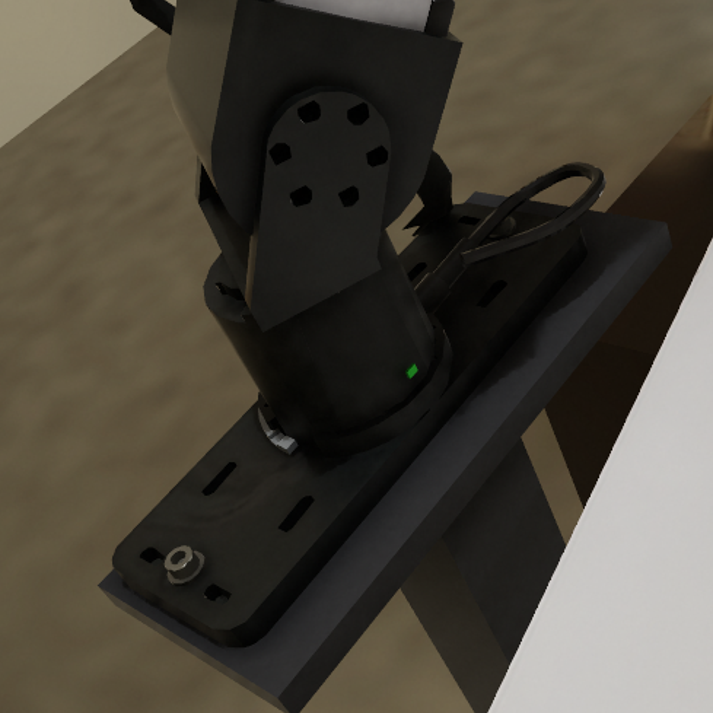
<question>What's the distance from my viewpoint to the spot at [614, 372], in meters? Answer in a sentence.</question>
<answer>The spot at [614, 372] lies at roughly 0.915 m from the camera.</answer>
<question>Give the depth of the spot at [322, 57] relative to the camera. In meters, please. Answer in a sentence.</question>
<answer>The image puts the spot at [322, 57] at a depth of 0.294 m.</answer>
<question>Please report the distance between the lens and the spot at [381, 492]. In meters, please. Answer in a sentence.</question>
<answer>The range from the camera to the spot at [381, 492] is 0.365 m.</answer>
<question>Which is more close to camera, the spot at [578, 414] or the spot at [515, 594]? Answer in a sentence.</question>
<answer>Of the spot at [578, 414] and the spot at [515, 594], the camera is closer to the spot at [515, 594].</answer>
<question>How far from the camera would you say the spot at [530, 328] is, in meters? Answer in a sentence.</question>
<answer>Measured from the camera, the spot at [530, 328] is 0.400 m away.</answer>
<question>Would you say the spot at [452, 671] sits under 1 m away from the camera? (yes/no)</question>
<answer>yes</answer>
